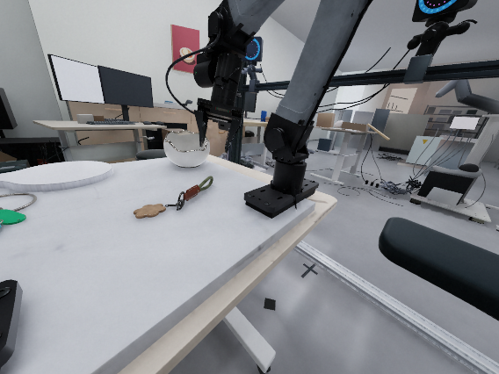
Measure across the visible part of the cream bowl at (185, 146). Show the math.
Actual size ~ 12.6 cm
Opposite edges: (164, 148), (209, 148)
Size in the image = 209 - 164 = 45 px
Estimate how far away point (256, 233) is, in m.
0.25
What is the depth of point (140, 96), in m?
1.85
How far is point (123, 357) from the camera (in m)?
0.12
